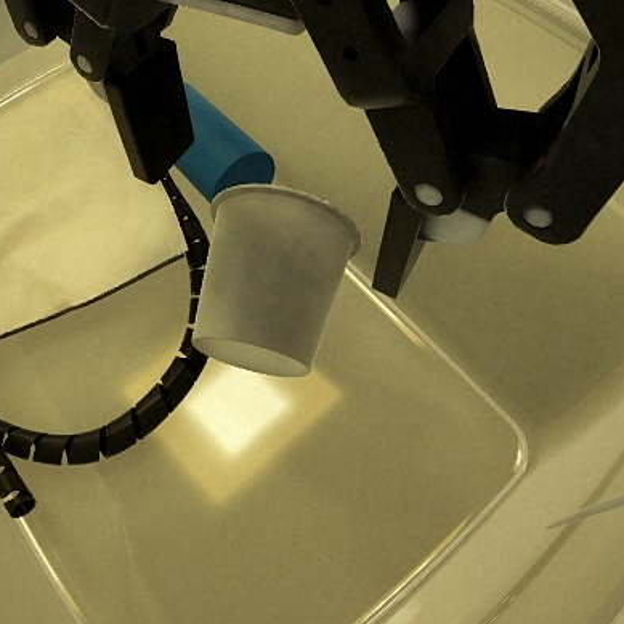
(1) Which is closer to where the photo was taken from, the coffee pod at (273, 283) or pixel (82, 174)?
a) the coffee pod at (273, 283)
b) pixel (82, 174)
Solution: a) the coffee pod at (273, 283)
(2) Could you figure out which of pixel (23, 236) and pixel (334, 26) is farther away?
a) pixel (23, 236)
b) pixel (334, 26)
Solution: a) pixel (23, 236)
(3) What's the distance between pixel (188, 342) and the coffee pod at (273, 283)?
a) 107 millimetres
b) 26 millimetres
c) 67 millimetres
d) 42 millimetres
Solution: d) 42 millimetres
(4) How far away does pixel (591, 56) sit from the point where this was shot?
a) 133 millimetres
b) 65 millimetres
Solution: b) 65 millimetres
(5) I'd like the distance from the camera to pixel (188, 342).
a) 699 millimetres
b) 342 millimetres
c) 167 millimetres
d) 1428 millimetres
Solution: c) 167 millimetres
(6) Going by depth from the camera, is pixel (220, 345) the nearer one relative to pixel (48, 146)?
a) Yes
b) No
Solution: a) Yes
